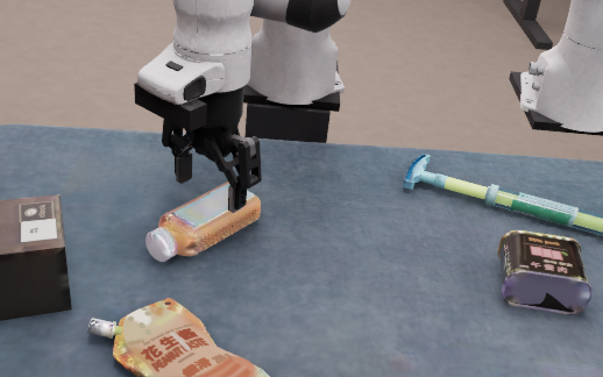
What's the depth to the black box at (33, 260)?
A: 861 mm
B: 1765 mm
A
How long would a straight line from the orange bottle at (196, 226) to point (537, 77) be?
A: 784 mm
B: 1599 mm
A
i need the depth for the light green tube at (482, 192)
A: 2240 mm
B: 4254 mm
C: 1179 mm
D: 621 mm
C
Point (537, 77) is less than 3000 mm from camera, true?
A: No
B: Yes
B
